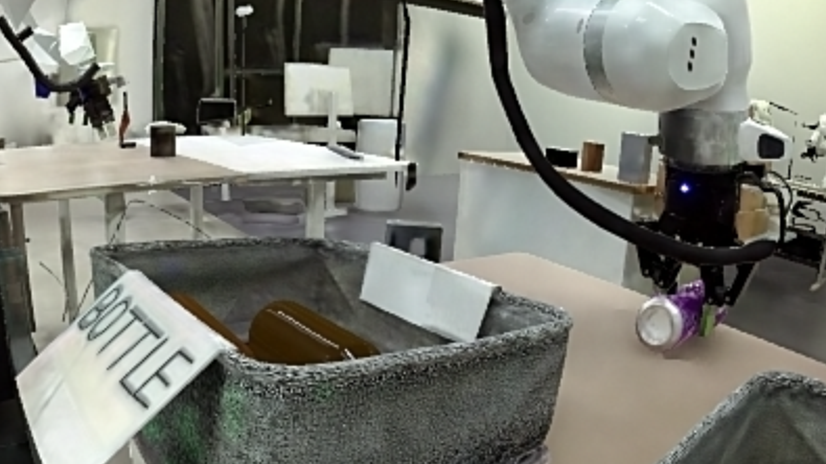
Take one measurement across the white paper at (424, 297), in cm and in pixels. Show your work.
True size ≈ 4.7 cm
Edge pixels: (415, 323), (437, 263)
Size in pixels = √((437 − 415)² + (323 − 263)²) = 64 px
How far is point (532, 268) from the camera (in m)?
0.761
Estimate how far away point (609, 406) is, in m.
0.408
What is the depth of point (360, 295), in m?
0.493
